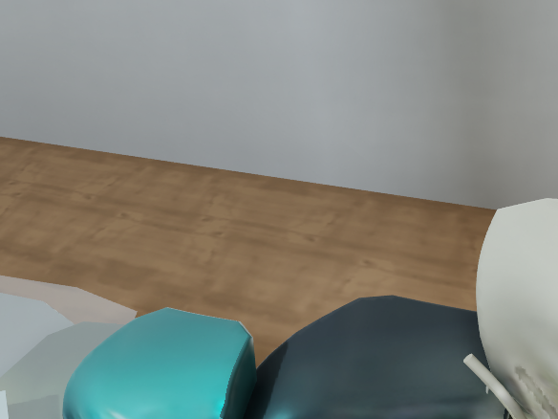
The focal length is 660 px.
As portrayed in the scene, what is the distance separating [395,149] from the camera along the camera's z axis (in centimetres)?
163.3

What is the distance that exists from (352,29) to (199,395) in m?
1.357

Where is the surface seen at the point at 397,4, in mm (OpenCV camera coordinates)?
(250, -438, 1416)

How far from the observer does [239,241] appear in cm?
162.7

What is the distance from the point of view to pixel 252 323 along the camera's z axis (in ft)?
4.586

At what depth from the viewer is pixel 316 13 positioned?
1503 mm

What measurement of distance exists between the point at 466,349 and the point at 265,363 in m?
0.081

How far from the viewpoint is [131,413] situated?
0.745 feet

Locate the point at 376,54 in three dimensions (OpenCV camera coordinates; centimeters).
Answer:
(22.0, -35.2, 150.2)

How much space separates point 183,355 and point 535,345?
0.400 ft

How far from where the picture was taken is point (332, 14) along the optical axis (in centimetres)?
149.0

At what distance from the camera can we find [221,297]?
147.2cm

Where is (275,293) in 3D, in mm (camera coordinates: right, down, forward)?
(-9, 183, 1465)

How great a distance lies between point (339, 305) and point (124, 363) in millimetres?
1193

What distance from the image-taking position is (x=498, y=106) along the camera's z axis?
146.2cm

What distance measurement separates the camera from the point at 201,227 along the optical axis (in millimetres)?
1692

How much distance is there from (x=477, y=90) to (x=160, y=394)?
4.443 ft
